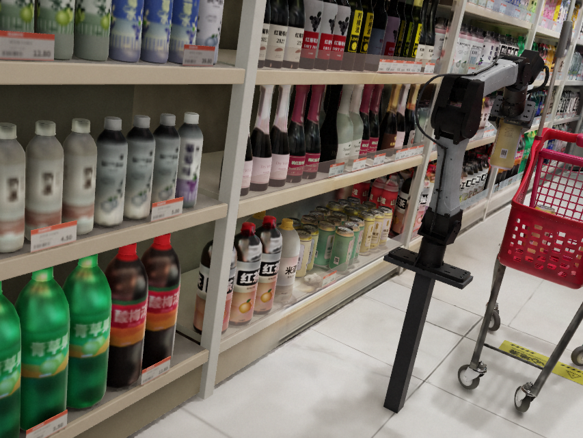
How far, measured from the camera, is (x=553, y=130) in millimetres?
1995

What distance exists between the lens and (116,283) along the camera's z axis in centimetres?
121.9

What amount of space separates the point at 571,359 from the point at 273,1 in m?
1.530

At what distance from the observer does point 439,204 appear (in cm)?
144.7

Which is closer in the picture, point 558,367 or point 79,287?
point 79,287

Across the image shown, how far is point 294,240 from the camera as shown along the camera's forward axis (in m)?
1.752

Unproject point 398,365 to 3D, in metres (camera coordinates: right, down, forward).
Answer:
(0.283, 0.386, 1.587)

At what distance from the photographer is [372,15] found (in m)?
1.713

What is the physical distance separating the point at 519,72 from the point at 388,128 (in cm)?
75.1

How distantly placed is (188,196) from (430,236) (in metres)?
0.597

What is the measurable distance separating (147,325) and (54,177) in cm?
46.5

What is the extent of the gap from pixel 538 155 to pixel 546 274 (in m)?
0.505

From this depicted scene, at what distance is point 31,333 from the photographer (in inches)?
42.02

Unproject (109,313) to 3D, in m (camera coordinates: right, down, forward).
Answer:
(-0.359, 0.185, 1.193)

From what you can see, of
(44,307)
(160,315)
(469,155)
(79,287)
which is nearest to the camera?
(44,307)

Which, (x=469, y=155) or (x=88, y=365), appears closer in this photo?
(x=88, y=365)

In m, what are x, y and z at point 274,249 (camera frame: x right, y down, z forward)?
(-0.047, 0.083, 1.648)

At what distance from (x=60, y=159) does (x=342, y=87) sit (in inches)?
38.11

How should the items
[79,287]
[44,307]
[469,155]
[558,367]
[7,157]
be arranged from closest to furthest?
[7,157] < [44,307] < [79,287] < [558,367] < [469,155]

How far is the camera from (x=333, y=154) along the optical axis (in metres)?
1.795

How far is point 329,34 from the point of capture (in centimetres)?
155.7

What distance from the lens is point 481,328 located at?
1782 millimetres

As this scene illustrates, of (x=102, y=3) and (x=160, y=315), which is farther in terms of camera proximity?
(x=160, y=315)
